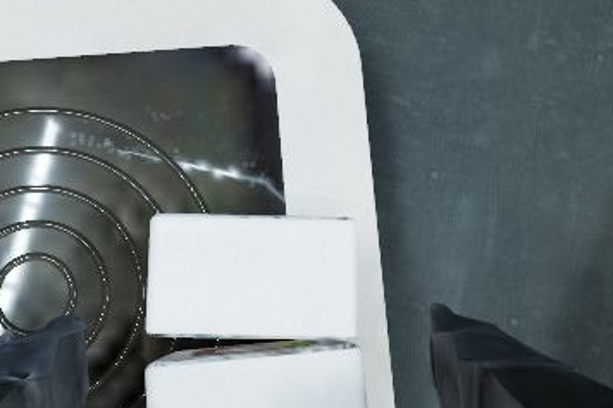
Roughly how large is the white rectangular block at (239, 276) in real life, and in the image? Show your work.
Physical span ≈ 3.6 cm
Endpoints: (148, 275), (356, 278)
Span in pixels = sqrt((356 - 148)^2 + (278 - 275)^2) = 208 px
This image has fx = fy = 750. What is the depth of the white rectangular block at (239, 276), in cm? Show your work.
Depth = focal length * physical span / span in pixels = 750 * 3.6 / 208 = 13.0 cm
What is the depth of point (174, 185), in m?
0.17
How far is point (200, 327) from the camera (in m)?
0.13
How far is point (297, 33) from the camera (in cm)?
17.7
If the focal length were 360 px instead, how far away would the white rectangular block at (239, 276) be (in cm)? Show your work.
Depth = focal length * physical span / span in pixels = 360 * 3.6 / 208 = 6.2 cm
